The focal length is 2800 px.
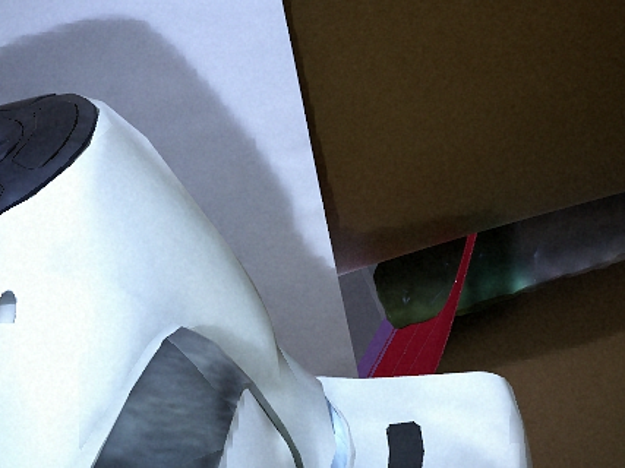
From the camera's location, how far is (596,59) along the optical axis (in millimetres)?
975

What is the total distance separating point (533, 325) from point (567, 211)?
1.88 inches

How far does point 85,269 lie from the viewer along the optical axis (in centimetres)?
68.9

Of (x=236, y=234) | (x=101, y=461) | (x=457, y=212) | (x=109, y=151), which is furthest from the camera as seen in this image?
(x=457, y=212)

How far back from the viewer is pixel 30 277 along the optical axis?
0.683 metres

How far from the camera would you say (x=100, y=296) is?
68.9cm

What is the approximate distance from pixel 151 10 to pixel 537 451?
302 millimetres

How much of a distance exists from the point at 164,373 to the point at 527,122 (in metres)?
0.337

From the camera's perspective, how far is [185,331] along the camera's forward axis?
70.6 centimetres

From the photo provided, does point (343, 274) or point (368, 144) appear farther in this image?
point (343, 274)

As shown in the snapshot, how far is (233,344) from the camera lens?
0.731 meters

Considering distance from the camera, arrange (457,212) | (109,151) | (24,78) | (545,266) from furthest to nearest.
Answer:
(545,266)
(457,212)
(24,78)
(109,151)

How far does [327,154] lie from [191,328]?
266mm

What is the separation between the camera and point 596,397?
1.101 meters

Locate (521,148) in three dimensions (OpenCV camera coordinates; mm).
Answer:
(75, -31, 1011)

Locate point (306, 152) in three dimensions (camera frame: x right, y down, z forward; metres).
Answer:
(-0.002, -0.026, 0.910)

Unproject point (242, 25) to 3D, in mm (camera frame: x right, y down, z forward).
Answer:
(-22, -65, 871)

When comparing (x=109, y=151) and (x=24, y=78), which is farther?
(x=24, y=78)

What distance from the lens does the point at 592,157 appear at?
1.038m

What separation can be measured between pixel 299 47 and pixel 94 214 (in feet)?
0.787

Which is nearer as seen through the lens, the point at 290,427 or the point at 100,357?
the point at 100,357

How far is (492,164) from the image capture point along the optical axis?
1016mm

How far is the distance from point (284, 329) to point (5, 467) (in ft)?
1.006
